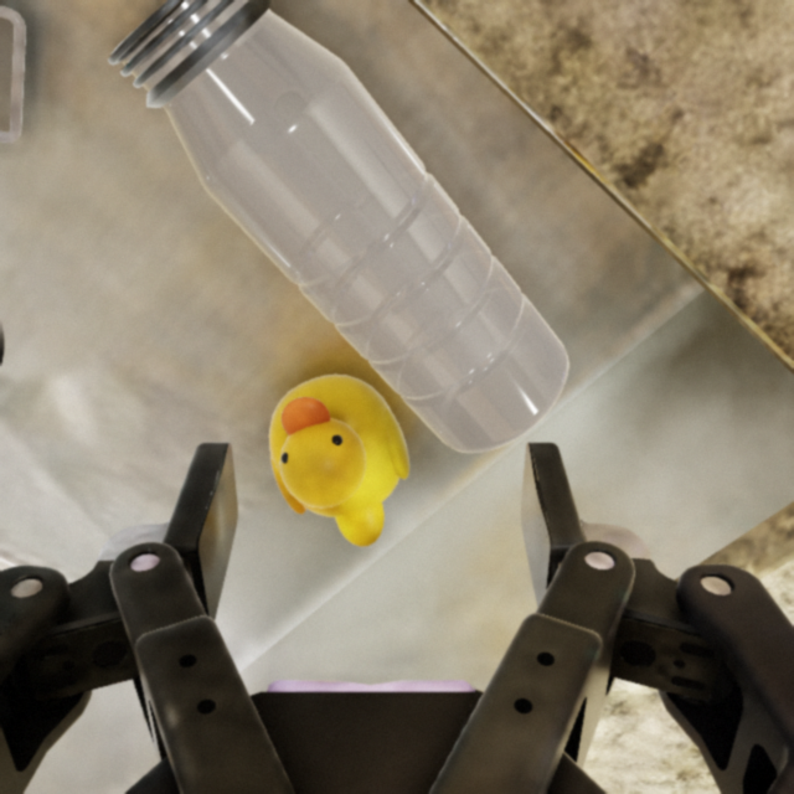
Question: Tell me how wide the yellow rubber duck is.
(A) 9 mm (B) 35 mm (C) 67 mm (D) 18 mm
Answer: (C) 67 mm

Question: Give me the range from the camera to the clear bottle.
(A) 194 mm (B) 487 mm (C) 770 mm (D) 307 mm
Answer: (D) 307 mm

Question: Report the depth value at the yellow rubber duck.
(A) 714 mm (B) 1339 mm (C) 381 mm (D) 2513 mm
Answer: (C) 381 mm

